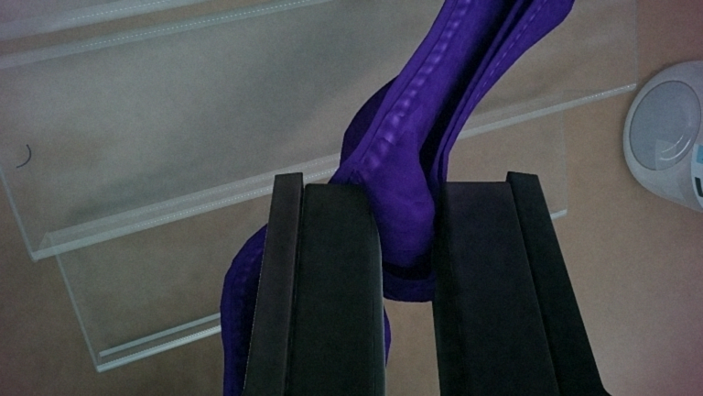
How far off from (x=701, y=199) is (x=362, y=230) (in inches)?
14.09

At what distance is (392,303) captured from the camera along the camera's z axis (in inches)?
16.75

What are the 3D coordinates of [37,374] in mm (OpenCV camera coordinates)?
(-165, 93, 358)

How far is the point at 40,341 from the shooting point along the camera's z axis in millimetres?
354

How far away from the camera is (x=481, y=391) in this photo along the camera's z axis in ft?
0.26

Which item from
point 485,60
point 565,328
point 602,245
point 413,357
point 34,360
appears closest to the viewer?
point 565,328

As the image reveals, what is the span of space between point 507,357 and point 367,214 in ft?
0.10

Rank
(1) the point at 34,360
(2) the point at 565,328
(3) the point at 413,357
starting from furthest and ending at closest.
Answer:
(3) the point at 413,357, (1) the point at 34,360, (2) the point at 565,328

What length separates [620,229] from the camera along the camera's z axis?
476mm

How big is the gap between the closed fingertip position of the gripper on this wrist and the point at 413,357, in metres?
0.34

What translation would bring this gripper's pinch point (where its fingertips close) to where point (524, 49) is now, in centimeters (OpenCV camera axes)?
(2.5, -3.4, 1.8)

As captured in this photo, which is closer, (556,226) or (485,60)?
(485,60)

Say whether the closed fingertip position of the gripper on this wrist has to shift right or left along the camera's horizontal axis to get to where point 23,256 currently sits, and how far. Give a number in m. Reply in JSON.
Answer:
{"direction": "left", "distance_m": 0.172}

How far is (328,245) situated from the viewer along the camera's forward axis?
9.8cm

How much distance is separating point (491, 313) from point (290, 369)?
2.7 cm

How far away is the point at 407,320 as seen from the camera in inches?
17.05

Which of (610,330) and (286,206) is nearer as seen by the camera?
(286,206)

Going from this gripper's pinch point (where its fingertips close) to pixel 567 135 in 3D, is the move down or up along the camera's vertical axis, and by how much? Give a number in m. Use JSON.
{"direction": "up", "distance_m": 0.045}

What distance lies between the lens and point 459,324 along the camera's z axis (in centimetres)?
8.9

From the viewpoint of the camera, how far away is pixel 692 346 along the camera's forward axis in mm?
538

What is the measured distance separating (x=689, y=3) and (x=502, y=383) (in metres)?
0.44

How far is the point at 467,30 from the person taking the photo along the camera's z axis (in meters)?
0.11

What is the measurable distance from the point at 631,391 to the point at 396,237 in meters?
0.49

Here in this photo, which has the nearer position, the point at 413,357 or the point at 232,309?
the point at 232,309

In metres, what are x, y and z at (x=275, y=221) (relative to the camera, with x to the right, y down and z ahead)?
(-0.011, 0.003, 0.101)

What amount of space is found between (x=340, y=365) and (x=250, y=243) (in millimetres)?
46

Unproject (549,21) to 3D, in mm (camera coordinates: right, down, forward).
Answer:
(38, -34, 131)
